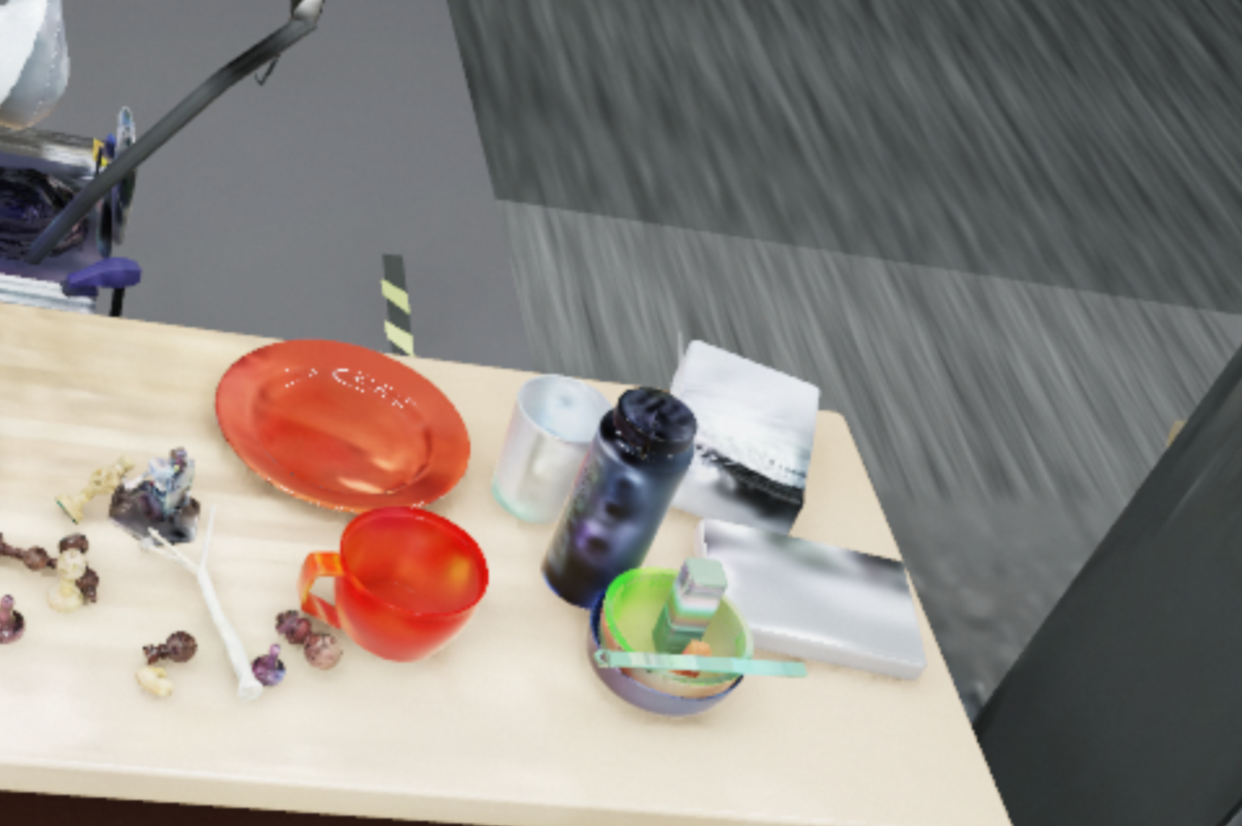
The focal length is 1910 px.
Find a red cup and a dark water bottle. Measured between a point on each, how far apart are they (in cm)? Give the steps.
Red cup: at (422, 557), depth ≈ 176.4 cm
Dark water bottle: at (578, 551), depth ≈ 176.9 cm
Offset across the image ≈ 14.4 cm
Depth offset = 176.9 - 176.4 = 0.5 cm
Distance = √(offset across the image² + depth offset²) = √(14.4² + 0.5²) = 14.4 cm
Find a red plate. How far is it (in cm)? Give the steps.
Pixel: (305, 442)
Edge pixels: (218, 385), (467, 468)
Size in pixels = √((467 - 218)² + (468 - 385)²) = 262 px
Physical size ≈ 25.8 cm
Distance = focal length × physical size / size in pixels = 1910 × 25.8 / 262 = 188.1 cm
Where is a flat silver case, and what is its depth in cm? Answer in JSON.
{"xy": [858, 611], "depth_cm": 186.0}
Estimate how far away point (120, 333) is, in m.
1.94
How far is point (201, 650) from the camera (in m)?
1.66
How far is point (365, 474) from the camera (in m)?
1.87
